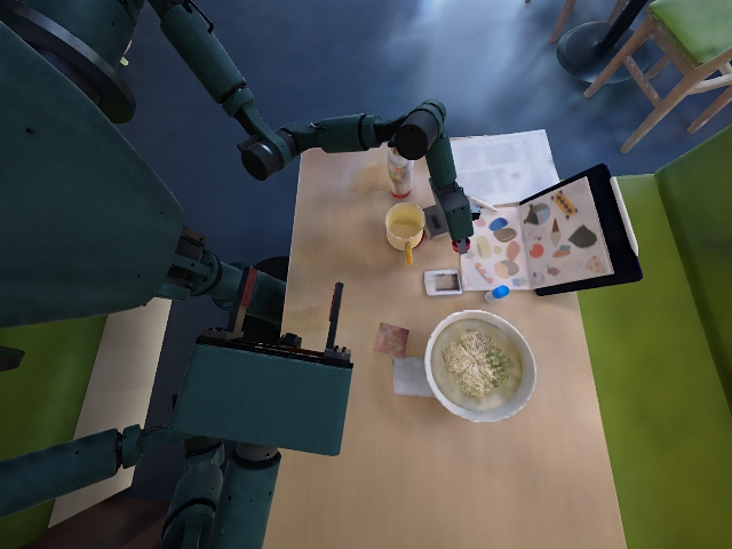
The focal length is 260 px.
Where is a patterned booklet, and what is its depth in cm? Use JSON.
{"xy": [578, 249], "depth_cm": 54.7}
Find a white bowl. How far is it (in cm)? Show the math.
Location: (492, 406)
Edges: (441, 404), (516, 329)
Span in pixels = sqrt((516 - 441)**2 + (404 - 329)**2) = 106 px
True span ~ 21.0 cm
Distance from the camera = focal length * true span / span in pixels = 260 * 21.0 / 106 = 51.5 cm
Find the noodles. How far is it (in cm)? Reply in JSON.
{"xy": [460, 356], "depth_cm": 52.8}
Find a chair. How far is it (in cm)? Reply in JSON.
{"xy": [710, 21], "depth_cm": 107.5}
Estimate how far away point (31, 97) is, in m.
0.277
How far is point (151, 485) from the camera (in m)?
1.314
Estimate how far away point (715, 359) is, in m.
0.765
